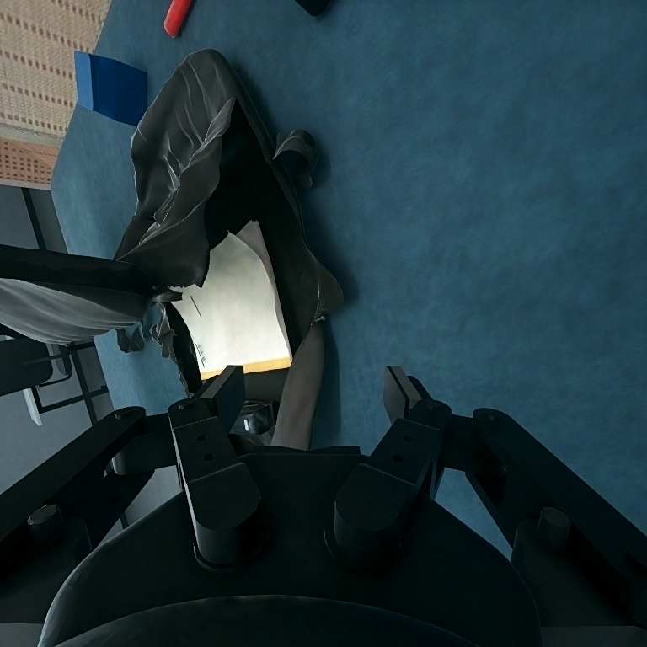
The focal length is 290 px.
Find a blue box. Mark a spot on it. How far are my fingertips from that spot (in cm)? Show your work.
Where the fingertips would meet: pixel (314, 382), depth ≈ 15.2 cm
Blue box: pixel (99, 92), depth ≈ 35.4 cm
Forward = object depth - fingertip depth = 35.4 - 15.2 = 20.2 cm
Right of the fingertips ≈ -26.5 cm
Down from the fingertips ≈ -30.9 cm
Distance = √(forward² + right² + down²) = √(20.2² + (-26.5)² + (-30.9)²) = 45.4 cm
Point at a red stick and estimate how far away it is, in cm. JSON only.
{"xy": [173, 16], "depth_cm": 30.1}
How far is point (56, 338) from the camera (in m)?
0.23
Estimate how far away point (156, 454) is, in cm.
10.0
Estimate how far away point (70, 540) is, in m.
0.06
